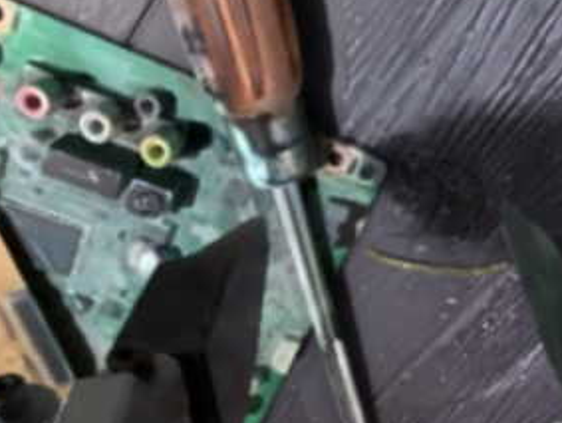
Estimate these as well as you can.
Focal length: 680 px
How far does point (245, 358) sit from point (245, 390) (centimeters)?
0.5 centimeters
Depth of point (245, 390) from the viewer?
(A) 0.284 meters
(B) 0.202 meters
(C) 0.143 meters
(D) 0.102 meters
(D)
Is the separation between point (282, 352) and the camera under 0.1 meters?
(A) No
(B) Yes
(A)
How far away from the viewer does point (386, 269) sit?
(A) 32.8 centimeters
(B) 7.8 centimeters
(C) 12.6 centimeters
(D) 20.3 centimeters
(D)
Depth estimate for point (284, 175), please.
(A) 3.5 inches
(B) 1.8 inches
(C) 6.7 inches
(C)
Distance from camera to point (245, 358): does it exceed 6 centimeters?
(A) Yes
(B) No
(A)
